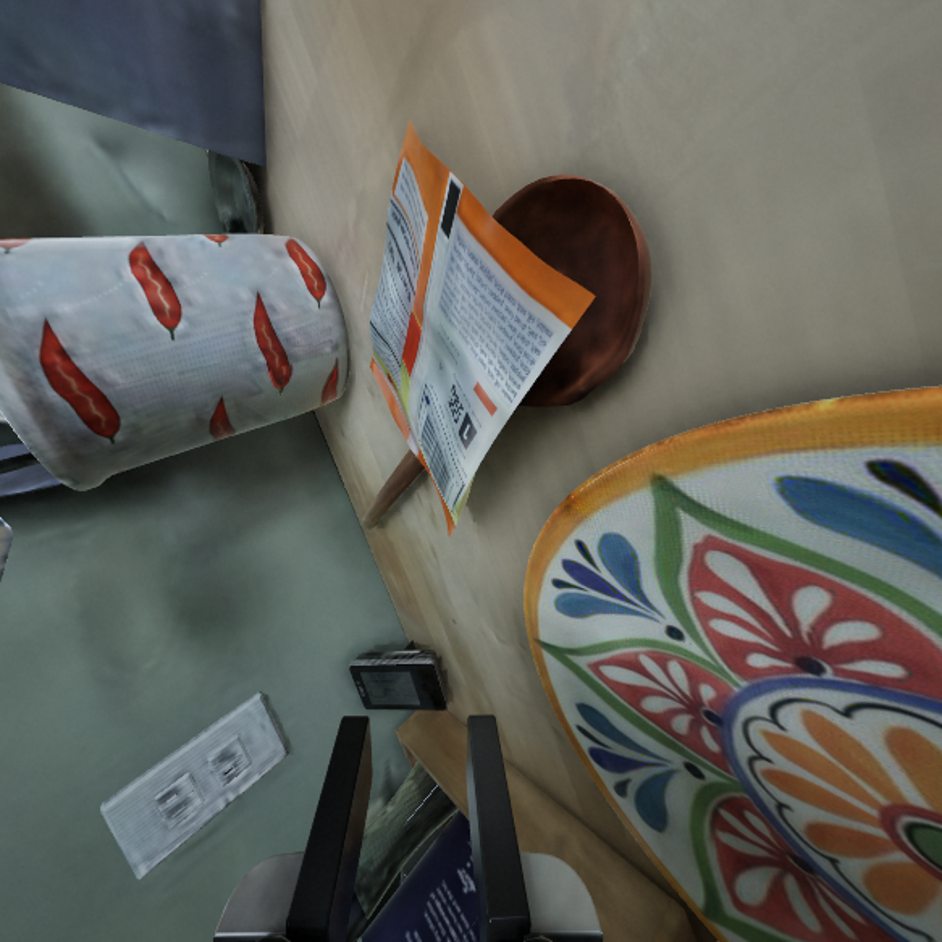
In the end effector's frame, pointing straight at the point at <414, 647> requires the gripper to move down.
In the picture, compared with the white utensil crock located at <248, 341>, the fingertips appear lower.
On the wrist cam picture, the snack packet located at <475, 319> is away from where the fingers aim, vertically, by 11 centimeters up.
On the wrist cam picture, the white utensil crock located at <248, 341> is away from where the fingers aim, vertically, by 11 centimeters up.
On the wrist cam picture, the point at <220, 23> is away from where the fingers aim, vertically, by 29 centimeters up.
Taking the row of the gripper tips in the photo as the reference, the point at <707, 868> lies below it.
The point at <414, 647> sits 33 centimeters from the gripper's fingertips.
